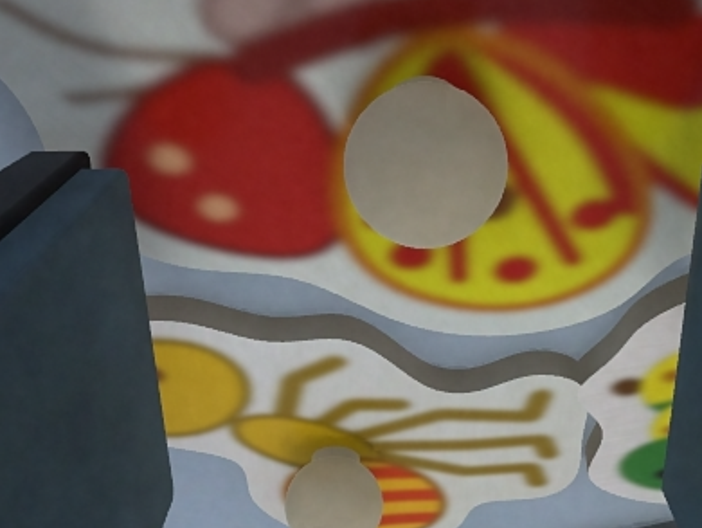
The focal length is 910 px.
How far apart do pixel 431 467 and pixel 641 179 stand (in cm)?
5.5

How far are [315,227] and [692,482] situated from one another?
0.127 feet

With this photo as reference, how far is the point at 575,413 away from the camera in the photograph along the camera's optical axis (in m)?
0.107

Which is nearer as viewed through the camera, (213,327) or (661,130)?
(661,130)

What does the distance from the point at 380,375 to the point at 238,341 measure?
0.016 metres

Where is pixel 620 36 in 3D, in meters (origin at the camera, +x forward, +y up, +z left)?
(0.067, 0.017, -0.020)

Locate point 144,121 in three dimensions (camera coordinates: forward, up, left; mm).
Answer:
(75, 11, 16)

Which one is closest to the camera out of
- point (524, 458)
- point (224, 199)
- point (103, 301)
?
point (103, 301)

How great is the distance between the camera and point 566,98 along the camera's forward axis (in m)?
0.071

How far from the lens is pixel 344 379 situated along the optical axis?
4.05 inches

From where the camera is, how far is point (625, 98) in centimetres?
7.1

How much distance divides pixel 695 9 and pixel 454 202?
0.073ft

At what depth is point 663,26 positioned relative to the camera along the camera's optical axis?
0.066m

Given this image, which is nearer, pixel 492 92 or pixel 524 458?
pixel 492 92

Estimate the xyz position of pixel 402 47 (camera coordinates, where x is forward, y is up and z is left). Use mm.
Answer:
(68, 16, -4)

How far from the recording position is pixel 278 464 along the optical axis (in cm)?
11.9

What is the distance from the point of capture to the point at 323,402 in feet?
0.350

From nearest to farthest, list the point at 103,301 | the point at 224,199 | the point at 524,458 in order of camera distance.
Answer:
the point at 103,301 < the point at 224,199 < the point at 524,458

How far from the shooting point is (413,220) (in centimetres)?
6.4

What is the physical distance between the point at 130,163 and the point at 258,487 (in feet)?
0.198

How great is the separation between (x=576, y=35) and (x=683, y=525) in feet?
0.124

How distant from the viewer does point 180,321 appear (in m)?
0.095

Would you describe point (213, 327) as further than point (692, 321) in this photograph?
Yes
